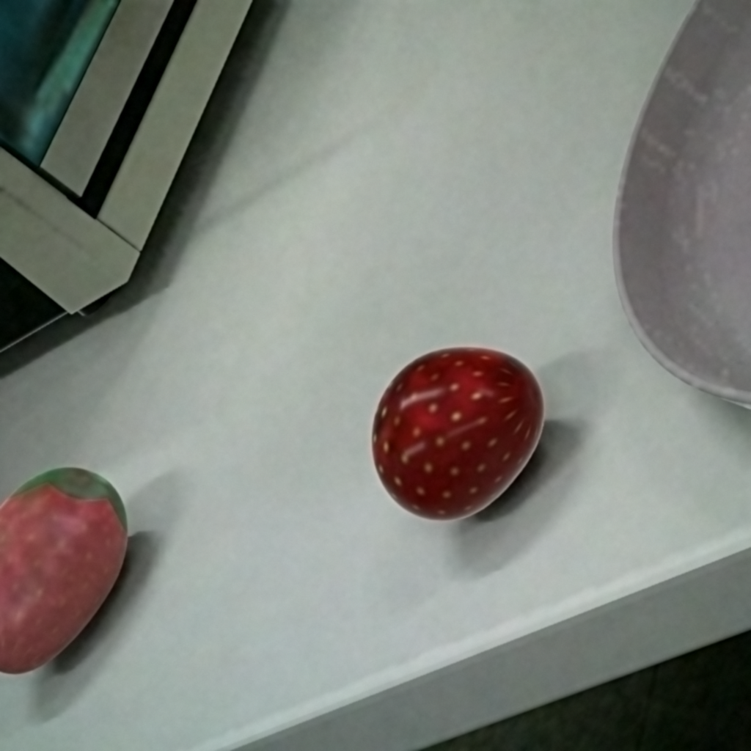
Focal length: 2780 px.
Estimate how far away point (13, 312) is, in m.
0.967
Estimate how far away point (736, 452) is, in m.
0.617
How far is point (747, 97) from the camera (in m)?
0.710
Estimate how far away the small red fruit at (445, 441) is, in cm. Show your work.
Actual span ≈ 4.5 cm
Endpoints: (402, 507), (505, 352)
Span in the image = √((505 − 402)² + (507 − 352)²) = 186 px
Depth = focal length × actual span / span in the image = 2780 × 4.5 / 186 = 67.3 cm
